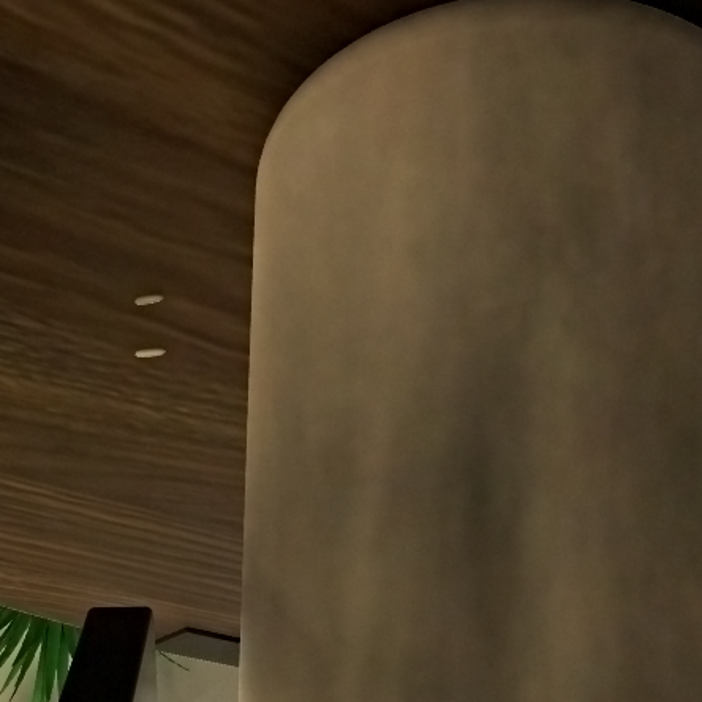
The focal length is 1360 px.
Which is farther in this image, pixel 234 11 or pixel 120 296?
pixel 120 296

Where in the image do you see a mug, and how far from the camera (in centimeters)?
(615, 478), 14.4 centimeters

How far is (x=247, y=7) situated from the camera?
187mm

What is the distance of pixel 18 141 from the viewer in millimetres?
213

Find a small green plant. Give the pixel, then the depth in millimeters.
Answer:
[56,655], 1393 millimeters

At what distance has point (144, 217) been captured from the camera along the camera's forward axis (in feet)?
0.759

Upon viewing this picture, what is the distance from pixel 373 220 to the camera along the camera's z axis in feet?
0.550

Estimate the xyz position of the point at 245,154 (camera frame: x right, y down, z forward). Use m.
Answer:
(-0.017, -0.031, 0.216)

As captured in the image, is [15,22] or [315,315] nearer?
[315,315]

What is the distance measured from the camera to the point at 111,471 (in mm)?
327

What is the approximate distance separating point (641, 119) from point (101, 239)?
0.344ft

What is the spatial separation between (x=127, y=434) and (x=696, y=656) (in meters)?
0.193

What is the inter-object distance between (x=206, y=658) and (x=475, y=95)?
33.6 cm

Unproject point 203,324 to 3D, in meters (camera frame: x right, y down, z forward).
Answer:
(-0.029, -0.005, 0.264)

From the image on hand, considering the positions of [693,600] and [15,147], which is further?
[15,147]

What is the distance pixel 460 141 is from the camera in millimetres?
167

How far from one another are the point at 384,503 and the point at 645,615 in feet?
0.100

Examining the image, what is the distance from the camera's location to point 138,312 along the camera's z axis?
0.259 meters

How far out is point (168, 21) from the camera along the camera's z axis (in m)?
0.190
